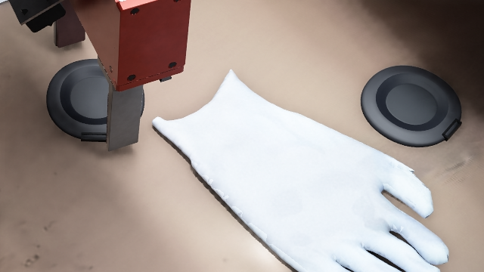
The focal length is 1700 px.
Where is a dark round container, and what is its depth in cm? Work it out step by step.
Pixel: (416, 106)
Endpoints: (366, 83), (457, 129)
Span in pixels = √((457 − 366)² + (129 − 83)²) = 102 px
Actual span ≈ 6.9 cm
Depth = focal length × actual span / span in pixels = 1700 × 6.9 / 102 = 115.0 cm
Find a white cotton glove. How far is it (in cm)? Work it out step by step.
Pixel: (270, 153)
Endpoints: (172, 120), (437, 264)
Span in pixels = √((437 − 172)² + (264 − 120)²) = 302 px
Actual span ≈ 19.4 cm
Depth = focal length × actual span / span in pixels = 1700 × 19.4 / 302 = 109.2 cm
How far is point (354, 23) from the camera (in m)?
1.175
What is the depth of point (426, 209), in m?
1.086
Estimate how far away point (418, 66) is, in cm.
116.2
